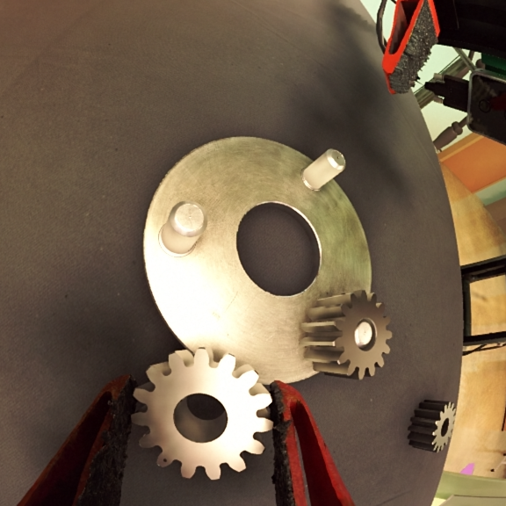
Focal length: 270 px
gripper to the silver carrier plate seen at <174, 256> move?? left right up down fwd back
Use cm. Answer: left 1.6, up 3.0, forward 4.7
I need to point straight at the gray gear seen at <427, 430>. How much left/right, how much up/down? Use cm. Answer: right 15.4, down 9.7
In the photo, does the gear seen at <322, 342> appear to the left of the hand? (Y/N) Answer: N.
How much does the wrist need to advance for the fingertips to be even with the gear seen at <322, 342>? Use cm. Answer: 2.8
